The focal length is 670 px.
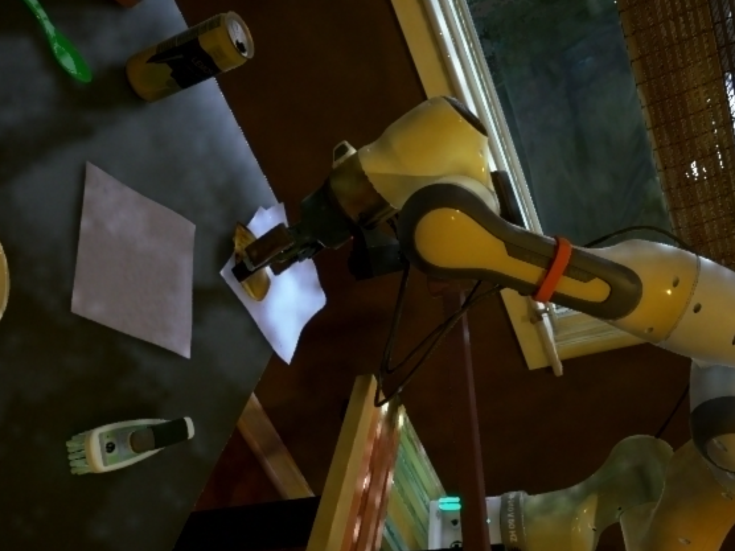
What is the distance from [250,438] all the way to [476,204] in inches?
62.90

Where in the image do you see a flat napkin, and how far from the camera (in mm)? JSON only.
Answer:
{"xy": [113, 284], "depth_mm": 660}

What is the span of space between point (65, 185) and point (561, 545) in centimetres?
85.6

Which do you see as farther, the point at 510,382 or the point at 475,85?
the point at 510,382

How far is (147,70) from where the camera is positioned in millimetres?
750

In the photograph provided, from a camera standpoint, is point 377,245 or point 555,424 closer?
point 377,245

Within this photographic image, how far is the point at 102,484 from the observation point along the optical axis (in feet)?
1.933

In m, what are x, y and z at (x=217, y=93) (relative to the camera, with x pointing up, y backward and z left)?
(0.260, -0.956, 0.214)

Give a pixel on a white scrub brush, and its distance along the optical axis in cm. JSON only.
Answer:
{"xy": [109, 439], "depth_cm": 57.1}

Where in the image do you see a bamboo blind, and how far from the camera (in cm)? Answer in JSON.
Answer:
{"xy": [692, 65], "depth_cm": 137.2}

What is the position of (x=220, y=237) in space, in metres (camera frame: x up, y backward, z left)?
(0.049, -0.866, 0.190)

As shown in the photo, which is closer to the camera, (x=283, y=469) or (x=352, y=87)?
(x=352, y=87)

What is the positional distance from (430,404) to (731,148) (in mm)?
999

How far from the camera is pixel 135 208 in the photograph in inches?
28.42

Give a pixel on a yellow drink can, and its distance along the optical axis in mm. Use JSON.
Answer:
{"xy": [188, 53], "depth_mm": 730}

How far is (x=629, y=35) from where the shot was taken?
53.68 inches

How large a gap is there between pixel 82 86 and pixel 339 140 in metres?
0.912

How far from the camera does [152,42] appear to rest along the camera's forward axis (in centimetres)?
83.8

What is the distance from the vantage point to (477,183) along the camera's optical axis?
753 millimetres

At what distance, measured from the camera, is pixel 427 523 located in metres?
1.085

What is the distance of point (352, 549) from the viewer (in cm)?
87.2

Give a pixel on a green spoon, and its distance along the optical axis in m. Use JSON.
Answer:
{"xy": [73, 64], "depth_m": 0.690}
